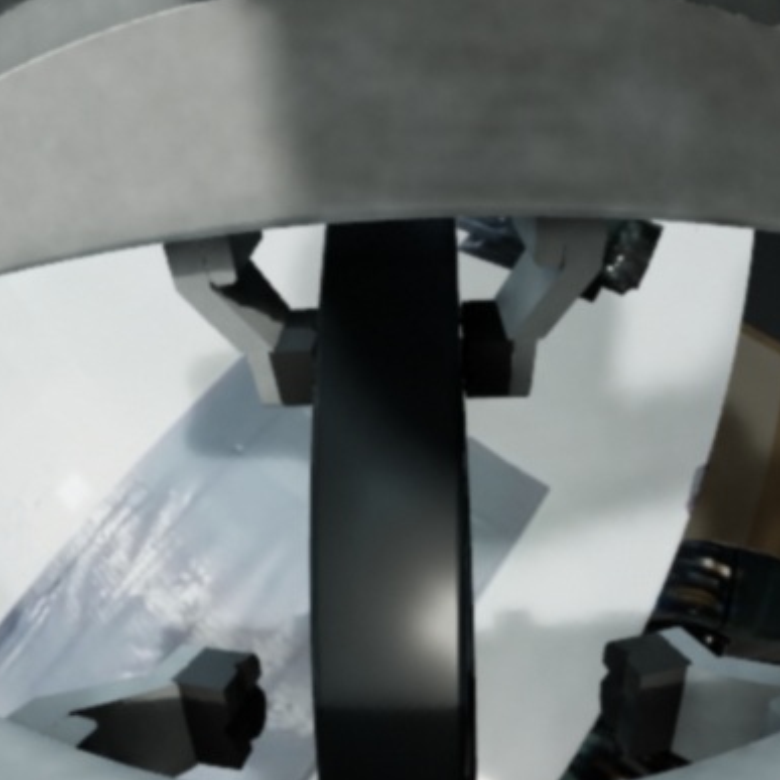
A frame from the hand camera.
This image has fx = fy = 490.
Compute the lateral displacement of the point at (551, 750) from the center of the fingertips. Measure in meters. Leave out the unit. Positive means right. 0.049
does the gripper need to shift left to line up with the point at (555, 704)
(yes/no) No
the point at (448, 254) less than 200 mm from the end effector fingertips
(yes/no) Yes
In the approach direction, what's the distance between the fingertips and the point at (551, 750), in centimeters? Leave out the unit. 7.9
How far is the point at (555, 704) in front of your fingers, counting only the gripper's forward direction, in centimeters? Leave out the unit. 8.9
